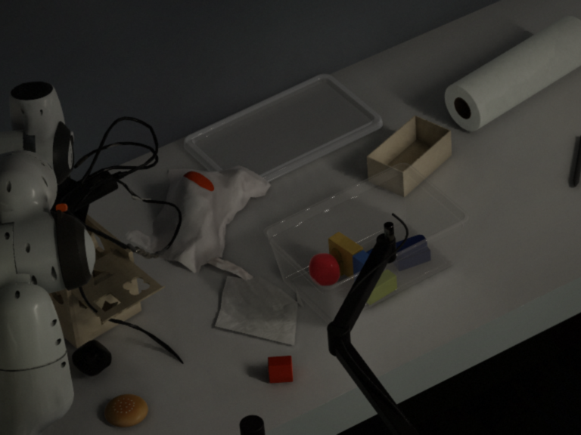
The range from the camera to the white cloth at pixel column 205, row 230 is 4.1 metres.
The plastic lid at pixel column 328, row 128 sits 4.4 metres from the camera.
The plastic lid at pixel column 328, row 128 and the white tissue at pixel column 274, row 320 sit about 0.5 metres from each other.
The camera is separated from the paper roll at pixel column 519, row 78 by 4.3 metres.
Pixel column 144, row 24 and the white cloth at pixel column 205, row 230 are 0.4 metres apart.
From the lens, the white tissue at pixel column 274, row 320 is about 4.0 metres away.
